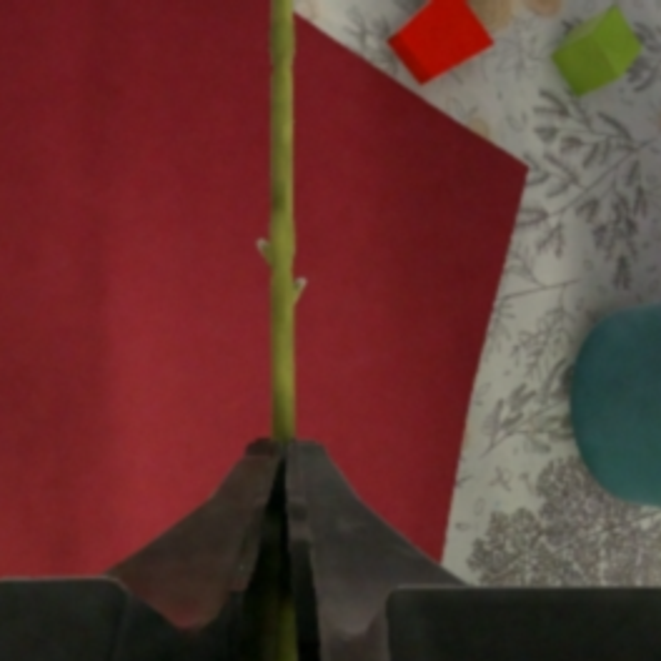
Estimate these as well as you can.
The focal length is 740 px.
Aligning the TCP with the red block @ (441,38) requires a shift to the right.
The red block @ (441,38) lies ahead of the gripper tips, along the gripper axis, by 22.6 cm.
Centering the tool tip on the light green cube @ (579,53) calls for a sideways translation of 13.7 cm right.
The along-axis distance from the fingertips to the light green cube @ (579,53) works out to 25.2 cm.
